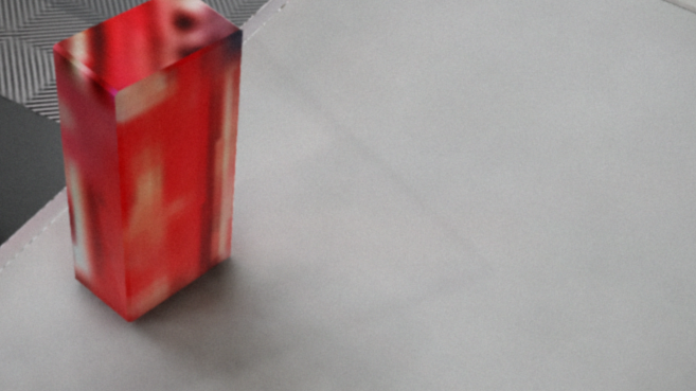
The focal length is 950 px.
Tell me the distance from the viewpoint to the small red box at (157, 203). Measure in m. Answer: 0.256
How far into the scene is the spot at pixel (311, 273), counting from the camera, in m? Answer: 0.308
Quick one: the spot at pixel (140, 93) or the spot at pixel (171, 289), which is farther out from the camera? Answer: spot at pixel (171, 289)
